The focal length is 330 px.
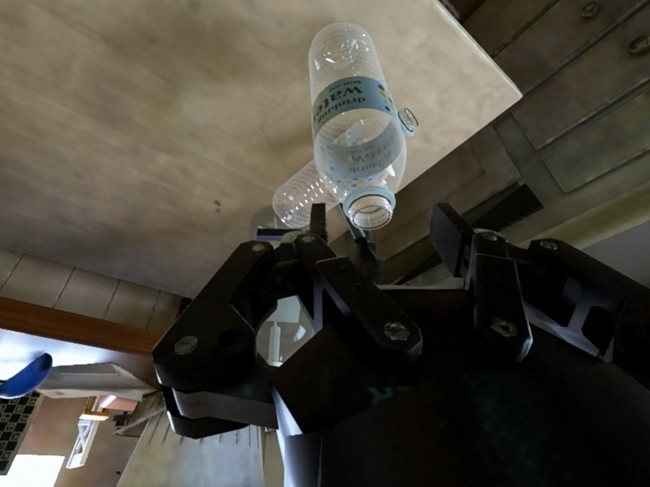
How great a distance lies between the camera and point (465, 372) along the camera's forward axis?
7.7cm

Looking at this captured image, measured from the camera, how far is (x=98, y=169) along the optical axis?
1.343ft

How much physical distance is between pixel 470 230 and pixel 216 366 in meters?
0.110

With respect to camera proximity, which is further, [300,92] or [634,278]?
[634,278]

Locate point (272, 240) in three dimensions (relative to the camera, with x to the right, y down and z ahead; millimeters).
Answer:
(-67, -6, 423)

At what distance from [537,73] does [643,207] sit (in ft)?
1.375

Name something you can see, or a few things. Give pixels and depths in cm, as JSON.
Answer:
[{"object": "blue utensil", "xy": [32, 377], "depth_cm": 44.7}, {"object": "water bottle", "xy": [365, 174], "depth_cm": 19.1}]

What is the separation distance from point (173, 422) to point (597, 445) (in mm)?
87

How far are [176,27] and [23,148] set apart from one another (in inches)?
10.15

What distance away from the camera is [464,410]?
43 mm

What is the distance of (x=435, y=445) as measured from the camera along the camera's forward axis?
4.1 cm

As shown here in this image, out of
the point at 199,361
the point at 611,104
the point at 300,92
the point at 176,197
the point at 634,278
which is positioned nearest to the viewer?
the point at 199,361

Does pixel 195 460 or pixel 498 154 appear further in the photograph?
pixel 498 154

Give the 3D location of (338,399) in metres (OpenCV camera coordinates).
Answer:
(0.003, 0.032, 0.071)

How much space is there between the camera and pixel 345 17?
27.6 centimetres

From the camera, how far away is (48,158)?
15.49 inches

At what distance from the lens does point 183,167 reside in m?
0.409

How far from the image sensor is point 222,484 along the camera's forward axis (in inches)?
19.78
